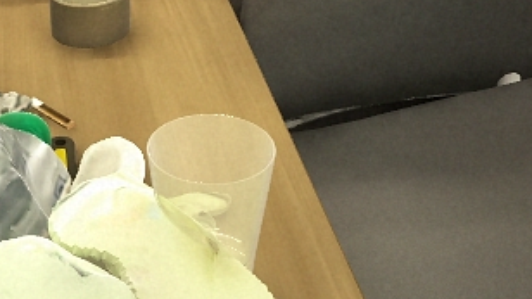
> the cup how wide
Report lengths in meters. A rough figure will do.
0.08m.
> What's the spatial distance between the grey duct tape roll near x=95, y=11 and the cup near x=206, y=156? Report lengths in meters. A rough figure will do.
0.33m.
